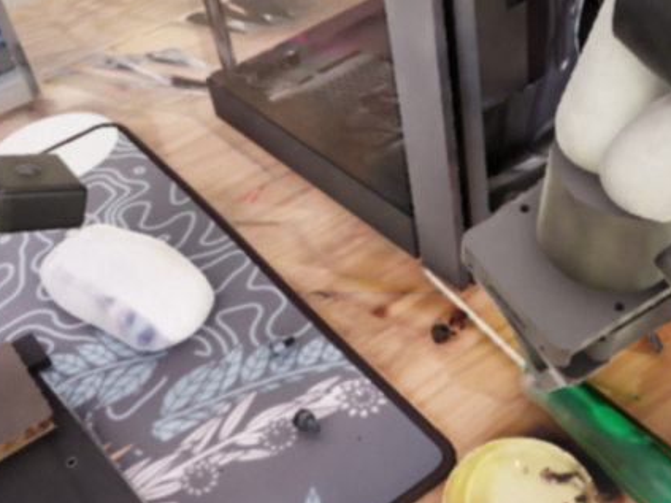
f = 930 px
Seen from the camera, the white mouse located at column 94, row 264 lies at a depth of 53.9 centimeters.
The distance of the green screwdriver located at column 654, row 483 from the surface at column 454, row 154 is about 18.3 centimeters.
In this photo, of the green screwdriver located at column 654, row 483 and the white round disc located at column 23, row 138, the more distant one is the white round disc.
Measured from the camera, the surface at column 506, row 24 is 70.4 centimeters away.
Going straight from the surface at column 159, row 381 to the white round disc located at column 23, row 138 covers 29.6 centimeters.
